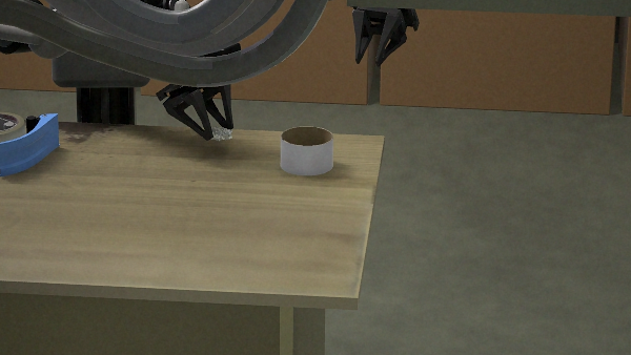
Find the distance between pixel <44, 153> and the camera. [cm] Reply in plain English.
=> Somewhere near 373 centimetres.
Under 800 centimetres from the camera, pixel <6, 170>?
=> Yes.
What distance is the white cardboard tape core near <313, 148> from the camera at in cm? Reply in plain English.
=> It's roughly 366 centimetres from the lens.
Camera distance of pixel <78, 64> in cm? Reply in plain English.
=> That's 416 centimetres.
How far does pixel <45, 42> lie from the point of view of this shot in cm? Reply in plain English.
=> Close to 387 centimetres.
Q: distance between the white cardboard tape core near <313, 148> and pixel <78, 64> in cm? Reply in plain English.
=> Close to 65 centimetres.
